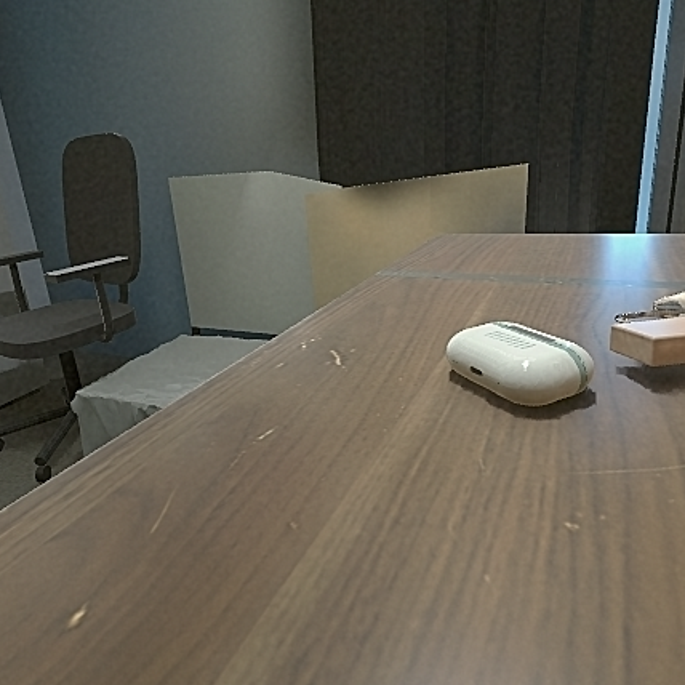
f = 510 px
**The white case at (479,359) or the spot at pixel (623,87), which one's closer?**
The white case at (479,359)

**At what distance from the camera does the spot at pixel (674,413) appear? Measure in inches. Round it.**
Around 8in

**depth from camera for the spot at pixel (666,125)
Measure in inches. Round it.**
Around 56in

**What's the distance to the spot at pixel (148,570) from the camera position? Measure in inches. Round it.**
Around 6in

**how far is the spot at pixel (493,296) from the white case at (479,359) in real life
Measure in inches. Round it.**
Around 6in

